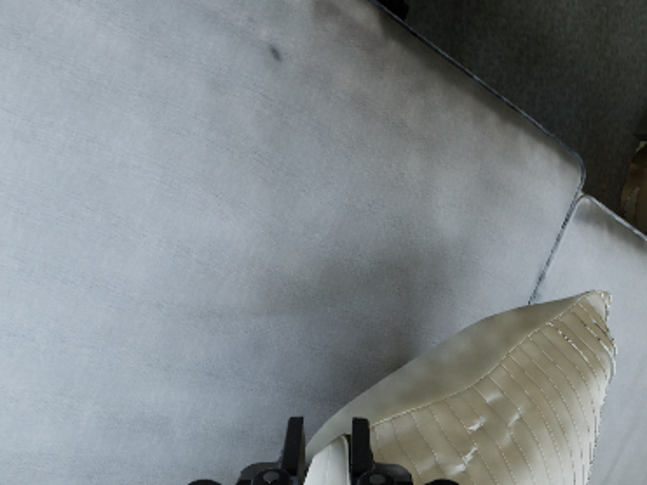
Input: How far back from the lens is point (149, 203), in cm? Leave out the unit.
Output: 34.0
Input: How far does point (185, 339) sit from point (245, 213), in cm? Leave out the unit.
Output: 10.2
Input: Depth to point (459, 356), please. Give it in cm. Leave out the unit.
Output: 27.1
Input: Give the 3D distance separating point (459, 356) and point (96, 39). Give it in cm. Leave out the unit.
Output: 28.8
